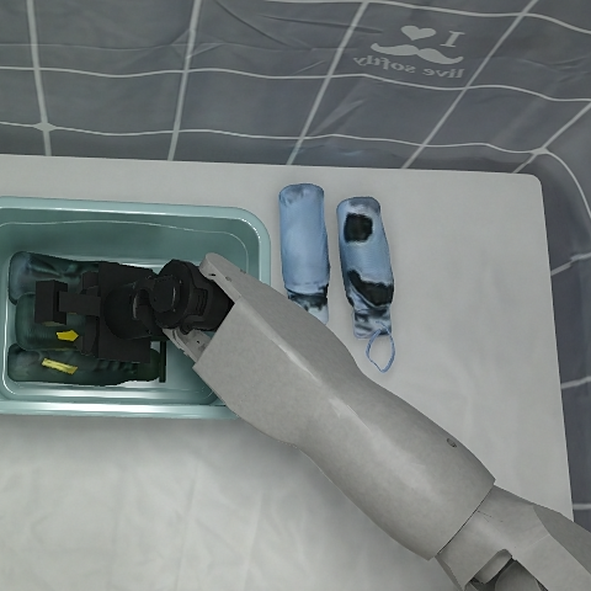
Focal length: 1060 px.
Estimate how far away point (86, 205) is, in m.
1.098
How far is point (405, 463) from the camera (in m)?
0.909
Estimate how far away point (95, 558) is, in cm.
121.1
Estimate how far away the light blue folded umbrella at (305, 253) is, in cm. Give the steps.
True size ≈ 5.7 cm
Edges: (280, 256), (328, 252)
Size in pixels = sqrt((328 - 280)^2 + (256 - 252)^2) = 48 px
Distance = focal length * true size / size in pixels = 1060 * 5.7 / 48 = 125.9 cm
